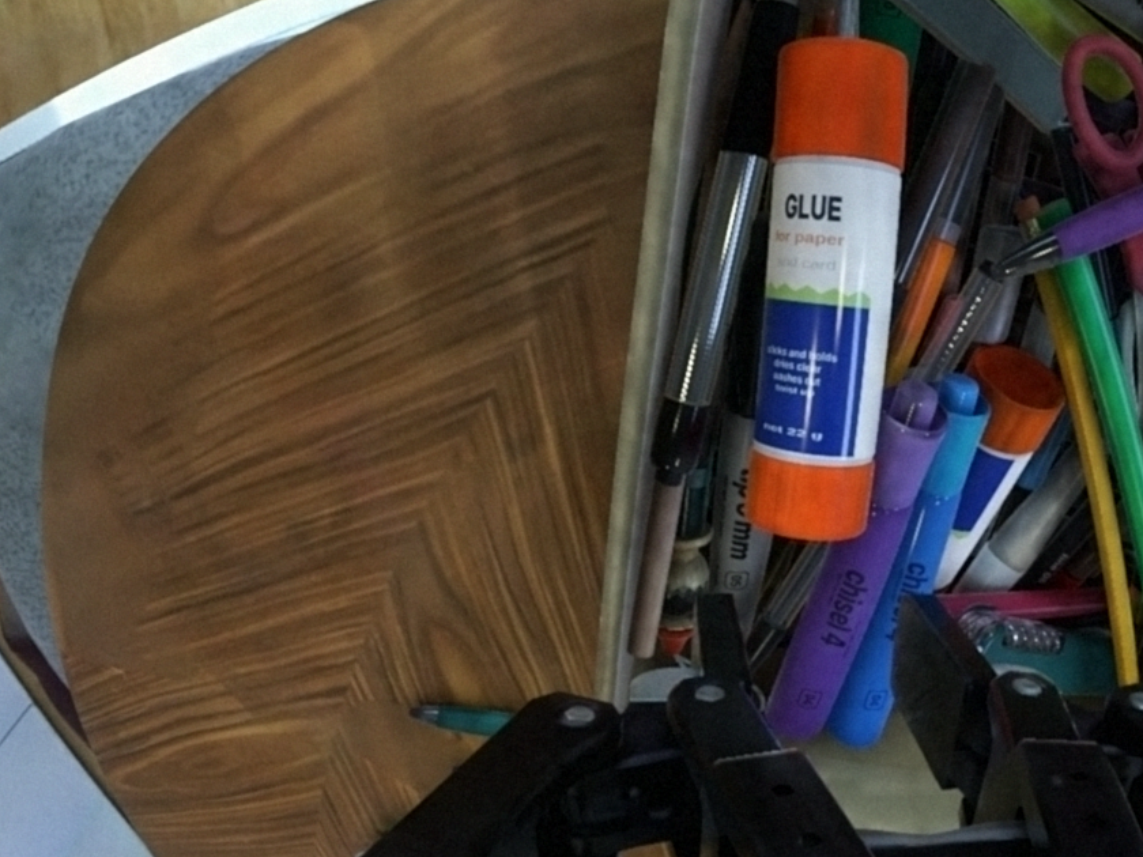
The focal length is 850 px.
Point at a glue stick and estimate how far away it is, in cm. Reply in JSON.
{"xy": [844, 382], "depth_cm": 16.3}
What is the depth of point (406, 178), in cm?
24.6
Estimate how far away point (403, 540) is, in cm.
32.3
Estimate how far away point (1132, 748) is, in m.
0.110
